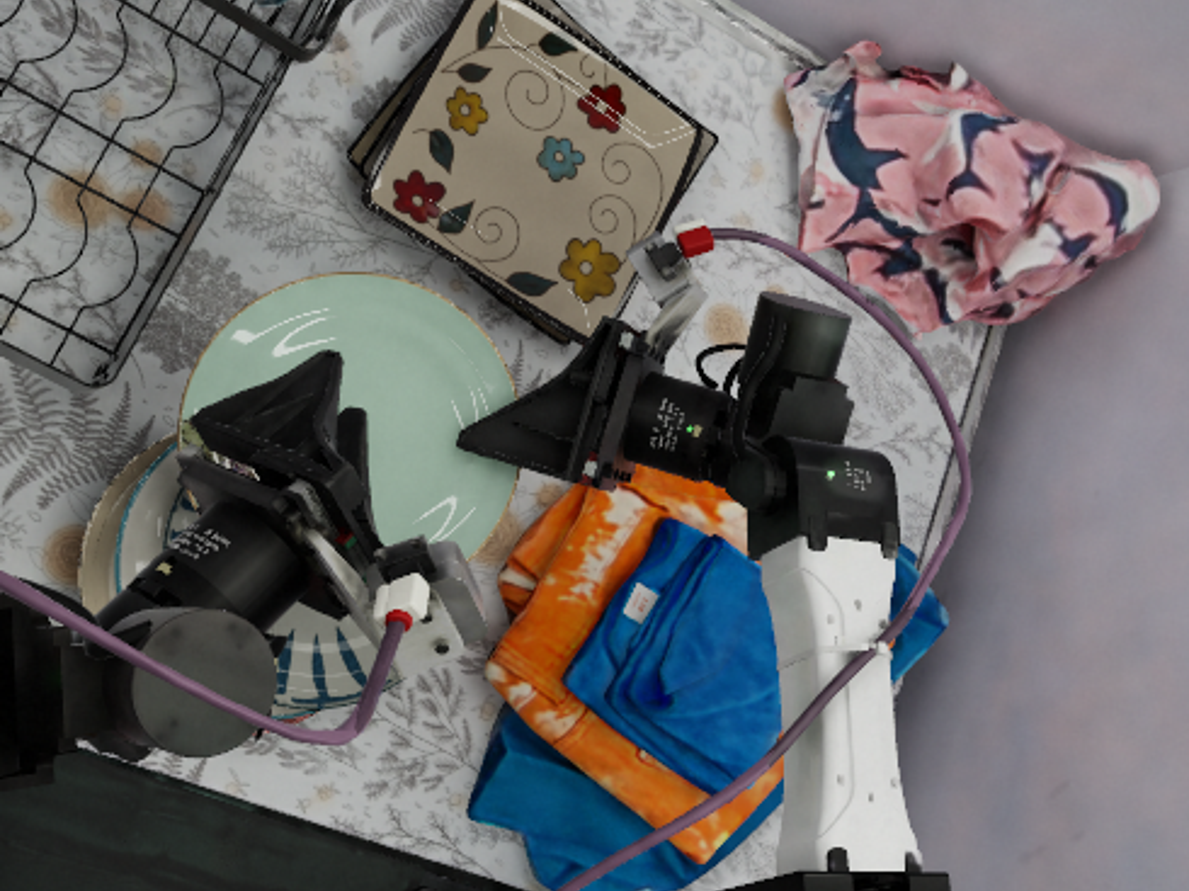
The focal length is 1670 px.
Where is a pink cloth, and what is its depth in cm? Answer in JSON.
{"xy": [896, 180], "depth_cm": 138.9}
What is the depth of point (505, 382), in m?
1.02
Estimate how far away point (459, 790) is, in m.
1.22
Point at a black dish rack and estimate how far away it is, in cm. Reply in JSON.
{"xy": [270, 35], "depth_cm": 95.0}
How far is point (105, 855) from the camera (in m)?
1.09
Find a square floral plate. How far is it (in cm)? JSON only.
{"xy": [479, 144], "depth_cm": 123.6}
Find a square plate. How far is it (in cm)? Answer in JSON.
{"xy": [391, 105], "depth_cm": 122.0}
